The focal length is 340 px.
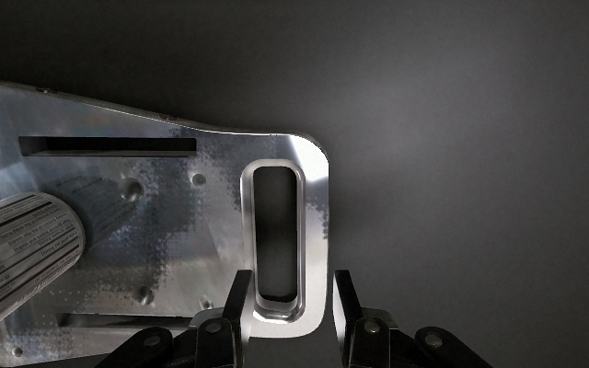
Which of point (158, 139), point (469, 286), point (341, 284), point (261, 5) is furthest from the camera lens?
point (469, 286)

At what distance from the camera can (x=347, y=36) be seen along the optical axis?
0.593 feet

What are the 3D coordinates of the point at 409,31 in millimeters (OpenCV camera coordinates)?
(61, -81, 179)

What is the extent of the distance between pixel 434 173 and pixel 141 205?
17.1 cm

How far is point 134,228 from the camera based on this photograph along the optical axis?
0.639ft

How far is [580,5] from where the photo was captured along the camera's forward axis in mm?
173

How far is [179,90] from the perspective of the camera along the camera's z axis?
19.2cm

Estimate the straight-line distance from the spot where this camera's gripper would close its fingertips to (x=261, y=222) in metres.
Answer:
0.06

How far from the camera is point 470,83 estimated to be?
18.6cm

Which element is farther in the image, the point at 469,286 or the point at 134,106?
the point at 469,286

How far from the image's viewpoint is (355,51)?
7.20 inches

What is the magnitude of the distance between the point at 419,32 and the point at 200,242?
0.550 feet

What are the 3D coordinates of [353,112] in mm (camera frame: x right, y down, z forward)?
(34, -41, 192)

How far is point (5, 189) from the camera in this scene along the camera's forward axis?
0.19 metres

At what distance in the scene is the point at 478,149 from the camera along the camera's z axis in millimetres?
196

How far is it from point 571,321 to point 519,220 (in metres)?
0.09

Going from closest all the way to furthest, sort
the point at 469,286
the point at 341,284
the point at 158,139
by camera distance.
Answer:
the point at 341,284 < the point at 158,139 < the point at 469,286

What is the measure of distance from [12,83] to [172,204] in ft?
0.36

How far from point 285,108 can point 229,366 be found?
5.44 inches

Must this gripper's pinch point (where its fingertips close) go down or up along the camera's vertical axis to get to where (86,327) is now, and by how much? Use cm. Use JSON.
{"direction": "down", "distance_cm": 4.4}

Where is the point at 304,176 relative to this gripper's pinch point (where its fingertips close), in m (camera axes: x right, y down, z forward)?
(0.006, -0.053, 0.024)

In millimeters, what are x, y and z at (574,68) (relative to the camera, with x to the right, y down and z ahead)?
(151, -62, 182)

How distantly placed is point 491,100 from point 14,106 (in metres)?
0.26

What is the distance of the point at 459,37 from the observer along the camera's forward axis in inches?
7.06

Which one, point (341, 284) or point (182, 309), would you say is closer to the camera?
point (341, 284)

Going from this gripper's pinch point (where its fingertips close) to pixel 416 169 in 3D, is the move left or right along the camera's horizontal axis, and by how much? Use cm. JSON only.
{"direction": "right", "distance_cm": 7.3}
